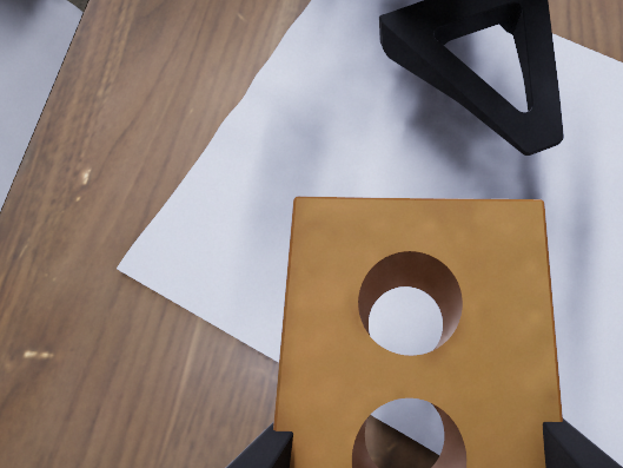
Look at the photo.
1. Of the spot at pixel x=130, y=345 and the spot at pixel x=2, y=198, which sits deeper in the scene?
The spot at pixel x=2, y=198.
2. I'd like to know the distance between the spot at pixel x=177, y=22 and the spot at pixel x=2, y=198.
0.335 m.
3. Given the spot at pixel x=413, y=218 and the spot at pixel x=88, y=232, return the one closer to the camera.
The spot at pixel x=413, y=218.
4. Report the depth value at the spot at pixel x=94, y=218.
0.248 m.
5. Camera-to-spot at pixel x=177, y=22 range?
0.277 m.
